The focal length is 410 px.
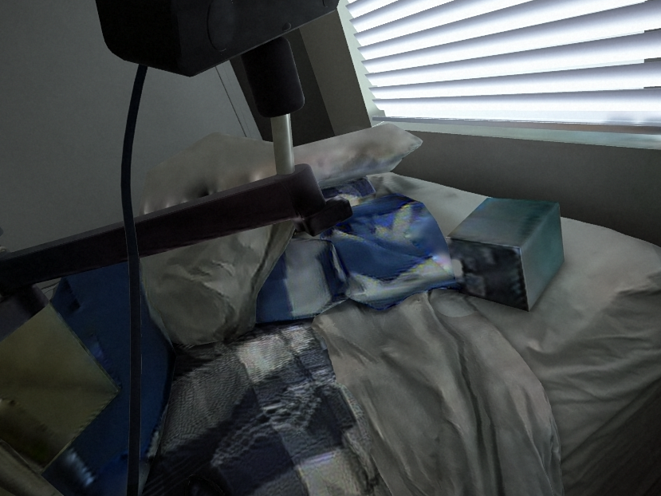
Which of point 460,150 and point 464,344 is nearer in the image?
point 464,344

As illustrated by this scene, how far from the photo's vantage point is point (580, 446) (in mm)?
483

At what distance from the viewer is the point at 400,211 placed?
83.3 cm

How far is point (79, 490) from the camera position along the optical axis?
1.679 ft

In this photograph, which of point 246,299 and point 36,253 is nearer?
point 36,253

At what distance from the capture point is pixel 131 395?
0.555 ft

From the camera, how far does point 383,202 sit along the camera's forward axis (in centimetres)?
87.8

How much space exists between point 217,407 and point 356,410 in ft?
0.665

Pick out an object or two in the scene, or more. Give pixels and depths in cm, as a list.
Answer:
- teal tissue box (506,231): 57.2 cm
- pale pillow (340,155): 103.4 cm

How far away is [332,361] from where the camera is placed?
0.594 metres

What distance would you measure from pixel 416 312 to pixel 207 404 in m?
0.336

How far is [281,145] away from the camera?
0.747 feet

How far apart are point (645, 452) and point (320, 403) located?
0.442 metres

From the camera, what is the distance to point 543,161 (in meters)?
0.918

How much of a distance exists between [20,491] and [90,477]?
0.109m

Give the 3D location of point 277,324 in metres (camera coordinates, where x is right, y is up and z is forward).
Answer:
(-0.097, -0.137, 0.733)

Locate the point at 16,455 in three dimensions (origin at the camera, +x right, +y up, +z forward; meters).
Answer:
(-0.345, -0.228, 0.446)

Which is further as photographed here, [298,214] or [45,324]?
[45,324]
